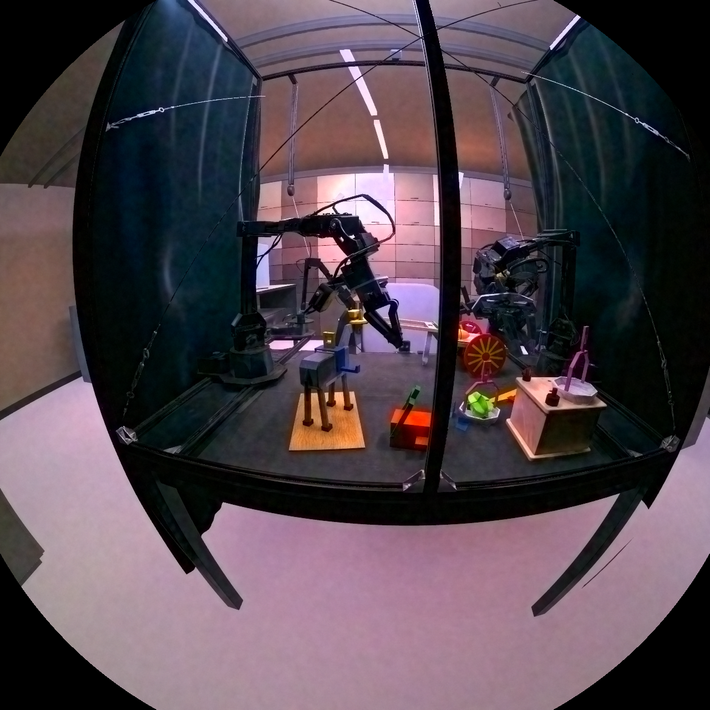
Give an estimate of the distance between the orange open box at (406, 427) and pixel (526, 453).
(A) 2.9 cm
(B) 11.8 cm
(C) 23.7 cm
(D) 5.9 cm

(C)

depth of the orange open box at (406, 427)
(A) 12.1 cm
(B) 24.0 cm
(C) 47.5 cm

(C)

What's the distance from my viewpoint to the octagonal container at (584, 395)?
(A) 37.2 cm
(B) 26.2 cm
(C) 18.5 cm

(A)

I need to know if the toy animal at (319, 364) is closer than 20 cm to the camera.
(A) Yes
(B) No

(B)

